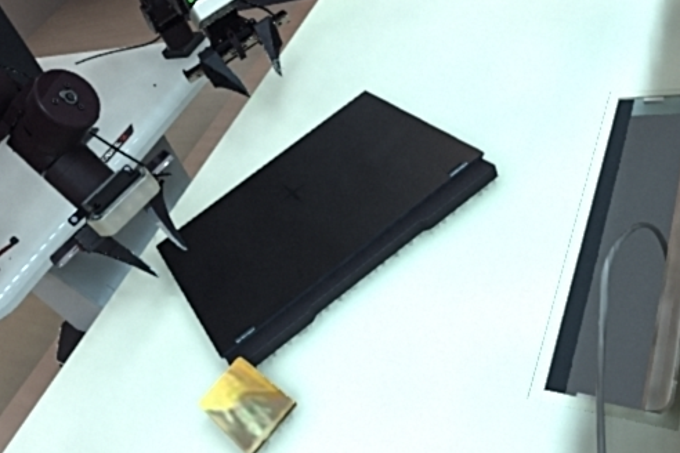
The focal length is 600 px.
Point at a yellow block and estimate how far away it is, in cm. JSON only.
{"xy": [243, 410], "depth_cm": 55.7}
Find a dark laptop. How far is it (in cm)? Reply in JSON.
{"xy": [371, 149], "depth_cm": 73.4}
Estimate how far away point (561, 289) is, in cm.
54.1
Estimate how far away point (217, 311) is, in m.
0.659
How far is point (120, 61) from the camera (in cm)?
132.2
